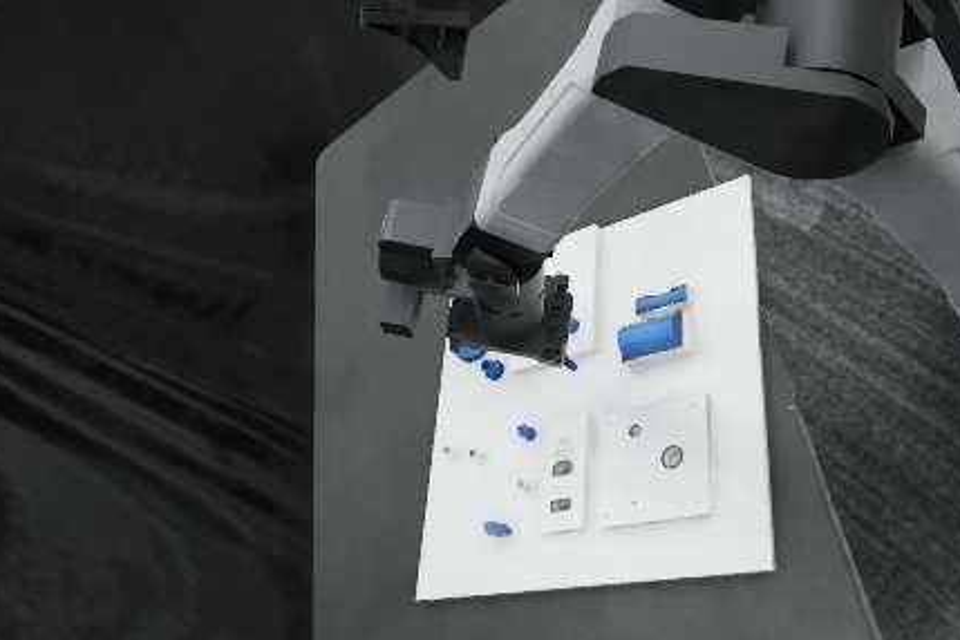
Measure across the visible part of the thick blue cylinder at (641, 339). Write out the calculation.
Actual size: about 6.1 cm
Edges: (617, 346), (680, 328)
Size in the image = sqrt((680 - 617)^2 + (346 - 328)^2) = 66 px
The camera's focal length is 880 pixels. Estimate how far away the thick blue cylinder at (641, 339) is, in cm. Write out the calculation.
Depth = focal length * actual size / size in the image = 880 * 6.1 / 66 = 81.3 cm
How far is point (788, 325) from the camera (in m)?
1.621
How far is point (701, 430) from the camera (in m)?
0.762
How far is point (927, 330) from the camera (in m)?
1.451
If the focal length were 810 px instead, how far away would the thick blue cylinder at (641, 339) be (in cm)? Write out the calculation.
Depth = focal length * actual size / size in the image = 810 * 6.1 / 66 = 74.9 cm
